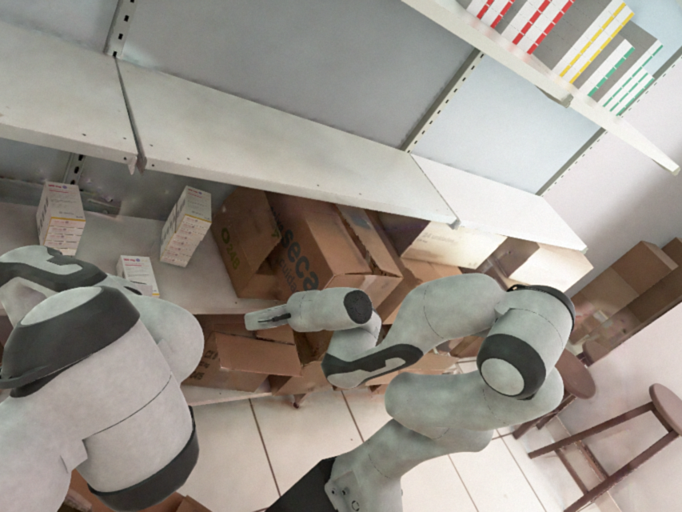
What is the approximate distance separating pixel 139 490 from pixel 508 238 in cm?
183.3

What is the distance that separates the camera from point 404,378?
99.1cm

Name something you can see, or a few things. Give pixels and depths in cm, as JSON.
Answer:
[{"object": "dark wooden stool", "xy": [662, 405], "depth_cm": 217.9}, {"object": "brown carton", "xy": [237, 234], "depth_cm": 144.5}, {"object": "white medicine box", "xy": [67, 216], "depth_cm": 115.8}]

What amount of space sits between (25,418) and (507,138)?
182.6 cm

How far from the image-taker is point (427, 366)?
204.1cm

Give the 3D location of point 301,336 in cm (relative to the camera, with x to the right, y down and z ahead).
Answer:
(-16.9, 34.3, 211.4)

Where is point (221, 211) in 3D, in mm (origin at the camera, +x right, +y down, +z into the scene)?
(-365, -135, 1525)

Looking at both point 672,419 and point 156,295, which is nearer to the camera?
point 156,295

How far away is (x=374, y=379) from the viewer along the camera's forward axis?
1.897m

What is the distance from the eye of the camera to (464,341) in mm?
2804

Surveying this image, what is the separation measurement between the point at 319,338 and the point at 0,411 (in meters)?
1.673

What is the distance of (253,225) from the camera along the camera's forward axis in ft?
4.608

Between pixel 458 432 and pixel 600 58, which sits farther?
pixel 600 58

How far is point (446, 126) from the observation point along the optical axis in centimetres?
169.5

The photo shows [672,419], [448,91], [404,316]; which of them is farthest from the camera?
[672,419]

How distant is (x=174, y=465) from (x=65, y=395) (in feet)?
0.392

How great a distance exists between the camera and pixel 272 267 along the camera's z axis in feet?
4.679

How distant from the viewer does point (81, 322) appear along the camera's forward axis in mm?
412
